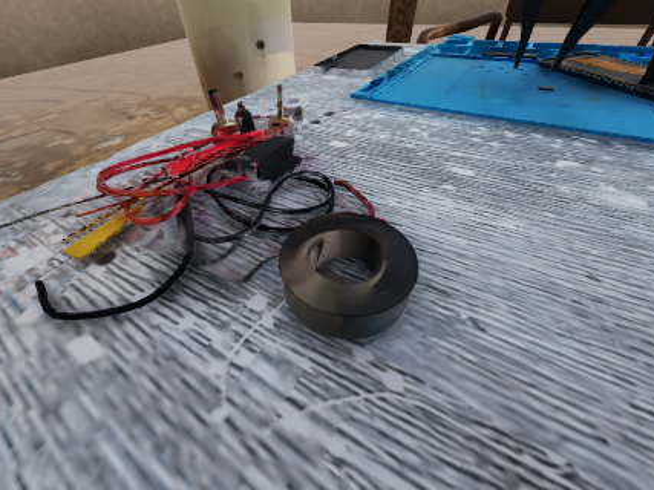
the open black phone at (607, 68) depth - 33 cm.
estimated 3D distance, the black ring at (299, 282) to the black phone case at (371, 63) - 45 cm.
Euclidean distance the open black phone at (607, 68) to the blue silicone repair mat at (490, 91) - 13 cm.
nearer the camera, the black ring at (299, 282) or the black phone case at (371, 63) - The black ring.
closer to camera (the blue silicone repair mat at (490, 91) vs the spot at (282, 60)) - The blue silicone repair mat at (490, 91).
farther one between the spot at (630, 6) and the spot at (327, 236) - The spot at (630, 6).
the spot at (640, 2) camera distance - 78 cm.
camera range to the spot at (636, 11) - 79 cm.
